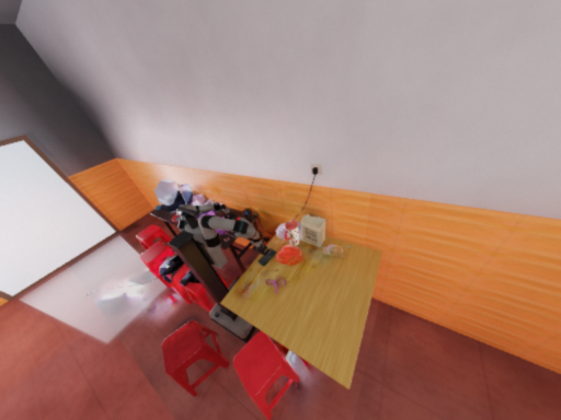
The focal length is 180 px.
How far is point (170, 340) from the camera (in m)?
1.446
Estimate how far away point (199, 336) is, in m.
1.436
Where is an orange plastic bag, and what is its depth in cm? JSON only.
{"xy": [288, 256], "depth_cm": 150.5}
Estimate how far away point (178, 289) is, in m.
2.020
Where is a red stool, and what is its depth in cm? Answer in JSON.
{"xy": [255, 371], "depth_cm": 119.8}
